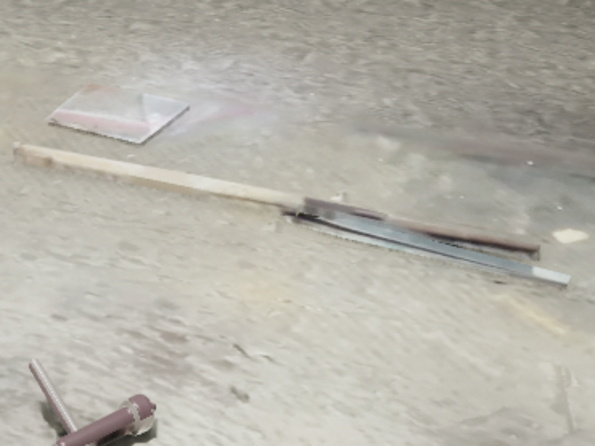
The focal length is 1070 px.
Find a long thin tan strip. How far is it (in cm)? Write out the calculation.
Position in the image: (200, 185)
Edge pixels: (13, 152), (538, 250)
Apparent span = sqrt((538 - 13)**2 + (250 - 152)**2) = 534 px
Real span ~ 21.6 cm
Depth = focal length * real span / apparent span = 1070 * 21.6 / 534 = 43.3 cm
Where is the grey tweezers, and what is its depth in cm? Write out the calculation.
Position in the image: (369, 232)
Edge pixels: (291, 215), (569, 281)
Apparent span = sqrt((569 - 291)**2 + (281 - 215)**2) = 286 px
Real span ~ 10.7 cm
Depth = focal length * real span / apparent span = 1070 * 10.7 / 286 = 40.0 cm
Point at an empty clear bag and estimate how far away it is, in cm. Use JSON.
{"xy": [143, 118], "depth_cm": 48.4}
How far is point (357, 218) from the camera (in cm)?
42.2
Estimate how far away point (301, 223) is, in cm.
42.1
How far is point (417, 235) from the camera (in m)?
0.418
